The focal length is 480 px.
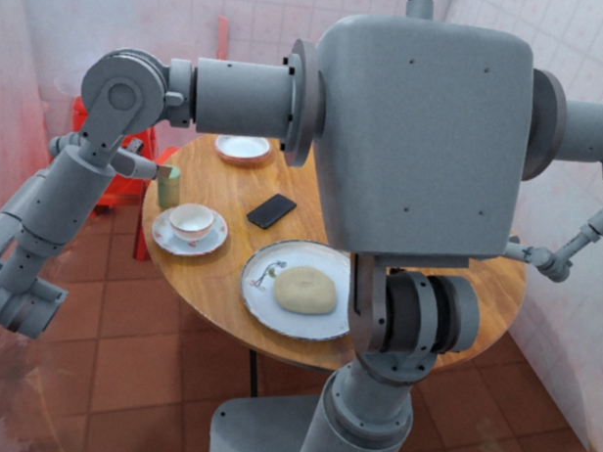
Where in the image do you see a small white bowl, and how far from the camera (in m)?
(194, 229), 1.324 m

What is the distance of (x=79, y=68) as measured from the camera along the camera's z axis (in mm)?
2312

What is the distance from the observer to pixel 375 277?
0.610m

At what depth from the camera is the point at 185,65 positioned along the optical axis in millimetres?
576

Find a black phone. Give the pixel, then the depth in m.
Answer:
[259, 215], 1.423 m

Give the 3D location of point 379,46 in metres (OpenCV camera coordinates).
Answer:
(0.094, -0.216, 0.566)

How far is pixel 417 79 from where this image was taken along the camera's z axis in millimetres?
573

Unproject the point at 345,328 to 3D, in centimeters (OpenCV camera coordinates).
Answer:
(10.5, 24.5, 114.2)

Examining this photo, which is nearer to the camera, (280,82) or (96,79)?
(96,79)

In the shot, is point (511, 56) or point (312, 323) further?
point (312, 323)

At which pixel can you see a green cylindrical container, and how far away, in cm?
[163,193], 134.4 cm

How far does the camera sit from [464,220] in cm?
59.0

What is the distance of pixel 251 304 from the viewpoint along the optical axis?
114.6 cm

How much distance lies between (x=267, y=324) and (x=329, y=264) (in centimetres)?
29.3

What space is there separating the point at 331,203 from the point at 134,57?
0.957 feet

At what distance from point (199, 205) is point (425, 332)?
858mm

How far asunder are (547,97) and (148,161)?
84.2 centimetres

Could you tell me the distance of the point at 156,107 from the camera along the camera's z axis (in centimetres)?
53.1

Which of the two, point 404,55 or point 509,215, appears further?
point 509,215

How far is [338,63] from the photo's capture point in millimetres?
577
